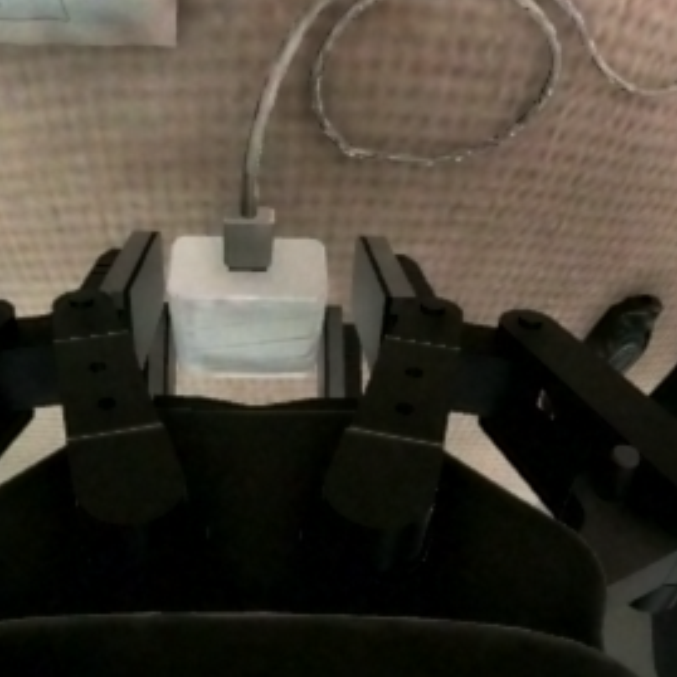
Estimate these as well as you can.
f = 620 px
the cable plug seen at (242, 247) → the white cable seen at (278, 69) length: 6.2 cm.
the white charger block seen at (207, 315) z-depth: 19.7 cm.
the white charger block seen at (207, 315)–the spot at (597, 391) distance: 13.3 cm.
